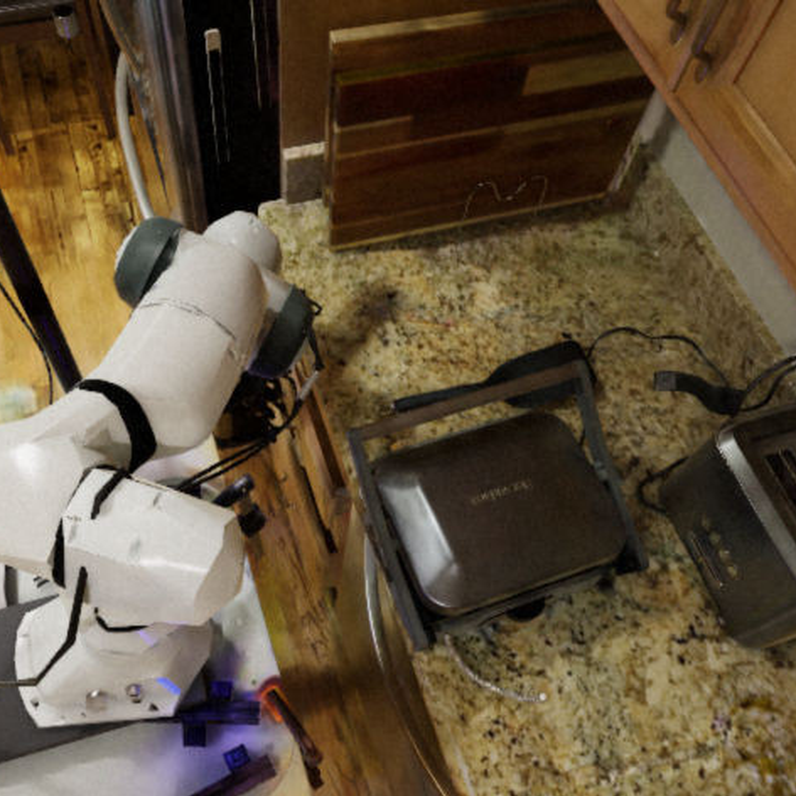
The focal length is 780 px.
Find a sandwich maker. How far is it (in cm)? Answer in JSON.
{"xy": [548, 542], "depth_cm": 94.6}
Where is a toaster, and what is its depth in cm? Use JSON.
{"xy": [781, 545], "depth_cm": 91.1}
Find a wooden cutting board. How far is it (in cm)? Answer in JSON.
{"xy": [459, 115], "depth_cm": 113.0}
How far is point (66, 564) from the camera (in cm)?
58.0
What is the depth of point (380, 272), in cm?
130.6
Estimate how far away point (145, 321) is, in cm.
65.8
